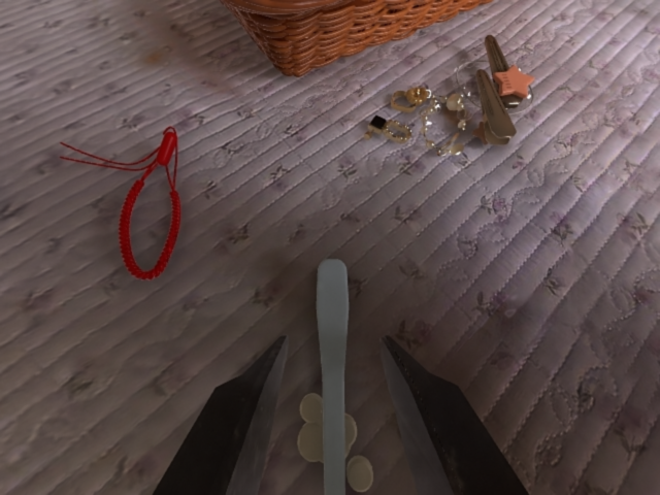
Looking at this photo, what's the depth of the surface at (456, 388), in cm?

6.1

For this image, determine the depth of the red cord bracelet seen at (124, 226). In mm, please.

119

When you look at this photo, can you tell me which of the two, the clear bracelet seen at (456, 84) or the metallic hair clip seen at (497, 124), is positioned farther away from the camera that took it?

clear bracelet

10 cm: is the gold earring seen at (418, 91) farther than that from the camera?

yes

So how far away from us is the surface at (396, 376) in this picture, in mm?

73

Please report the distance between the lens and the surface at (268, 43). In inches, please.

5.9

